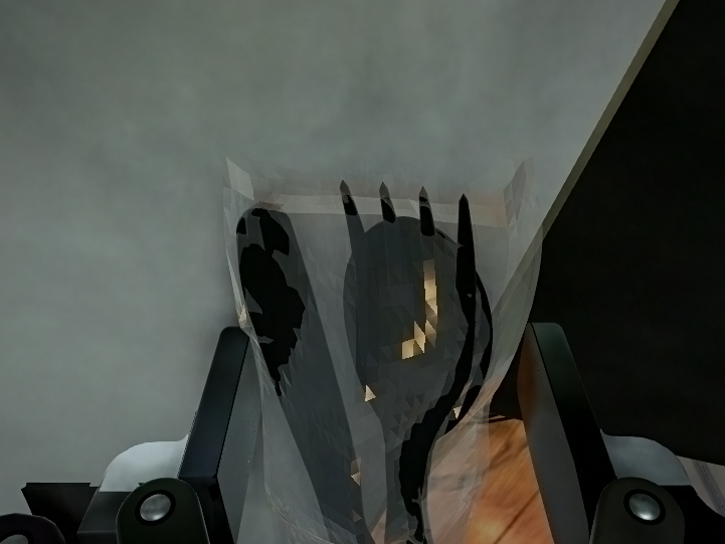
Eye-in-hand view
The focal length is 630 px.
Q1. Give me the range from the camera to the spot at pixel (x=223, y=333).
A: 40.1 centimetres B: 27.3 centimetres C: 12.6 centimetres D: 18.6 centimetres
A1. C

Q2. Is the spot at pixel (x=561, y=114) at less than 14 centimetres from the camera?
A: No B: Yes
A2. B

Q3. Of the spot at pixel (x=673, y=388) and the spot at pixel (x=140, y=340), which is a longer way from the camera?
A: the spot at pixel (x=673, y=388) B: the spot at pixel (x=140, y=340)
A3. A

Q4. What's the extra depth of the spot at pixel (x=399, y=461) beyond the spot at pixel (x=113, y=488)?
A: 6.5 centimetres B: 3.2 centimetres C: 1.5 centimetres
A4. B

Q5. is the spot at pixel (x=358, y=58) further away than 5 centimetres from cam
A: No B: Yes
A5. B

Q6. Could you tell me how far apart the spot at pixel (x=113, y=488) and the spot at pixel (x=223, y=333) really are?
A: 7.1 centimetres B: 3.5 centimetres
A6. B

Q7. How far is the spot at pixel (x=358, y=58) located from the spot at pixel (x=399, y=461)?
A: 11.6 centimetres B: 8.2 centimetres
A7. B

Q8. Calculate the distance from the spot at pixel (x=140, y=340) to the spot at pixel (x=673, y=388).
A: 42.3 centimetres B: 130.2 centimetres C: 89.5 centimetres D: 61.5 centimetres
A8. A

